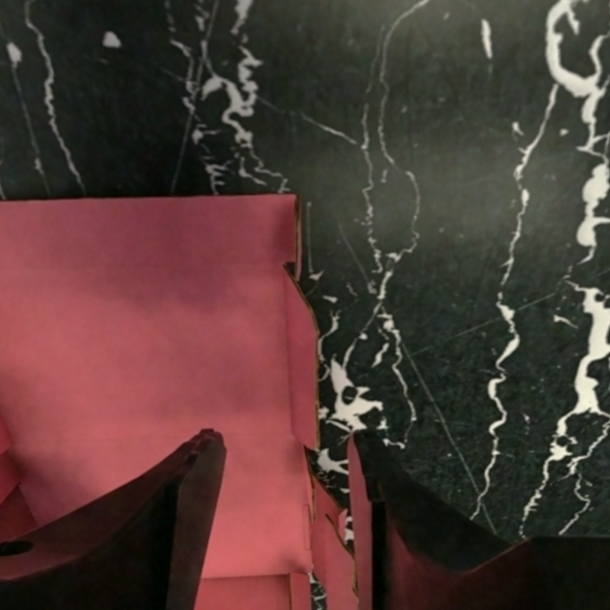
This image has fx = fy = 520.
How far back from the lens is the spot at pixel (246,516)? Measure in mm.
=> Approx. 245 millimeters.
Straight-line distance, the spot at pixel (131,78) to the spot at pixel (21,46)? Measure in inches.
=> Approx. 1.1 inches.
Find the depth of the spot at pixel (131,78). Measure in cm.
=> Approx. 14.7 centimeters.
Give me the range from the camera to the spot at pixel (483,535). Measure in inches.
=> Approx. 3.0 inches.
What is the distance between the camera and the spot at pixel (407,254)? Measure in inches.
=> Approx. 6.9 inches.
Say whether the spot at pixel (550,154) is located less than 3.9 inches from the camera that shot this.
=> No.
